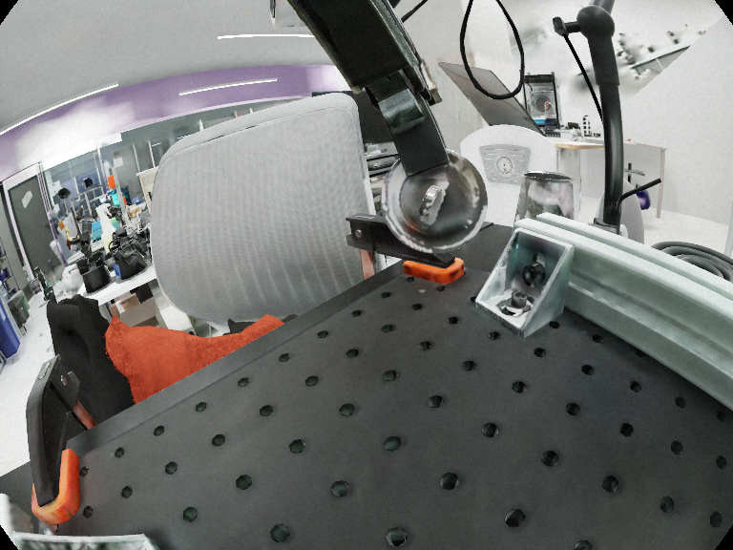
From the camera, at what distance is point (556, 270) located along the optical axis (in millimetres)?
131

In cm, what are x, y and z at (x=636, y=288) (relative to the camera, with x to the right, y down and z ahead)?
(12.3, 0.6, 10.1)

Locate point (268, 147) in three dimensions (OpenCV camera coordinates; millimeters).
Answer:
(-179, -233, 508)

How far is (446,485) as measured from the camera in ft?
0.285

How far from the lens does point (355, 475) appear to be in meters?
0.088

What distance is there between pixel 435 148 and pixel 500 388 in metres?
0.109

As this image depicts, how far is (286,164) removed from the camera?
0.503 meters

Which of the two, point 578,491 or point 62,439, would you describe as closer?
point 578,491

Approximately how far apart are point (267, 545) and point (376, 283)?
19.5cm

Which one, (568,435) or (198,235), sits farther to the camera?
(198,235)

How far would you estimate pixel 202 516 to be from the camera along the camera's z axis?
72 millimetres

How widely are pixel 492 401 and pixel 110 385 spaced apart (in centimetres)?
31.5

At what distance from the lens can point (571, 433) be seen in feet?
0.272

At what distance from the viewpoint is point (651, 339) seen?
0.315 feet

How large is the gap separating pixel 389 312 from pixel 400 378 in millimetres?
54

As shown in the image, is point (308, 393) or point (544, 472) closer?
point (544, 472)

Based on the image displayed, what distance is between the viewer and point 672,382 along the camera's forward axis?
0.082 metres
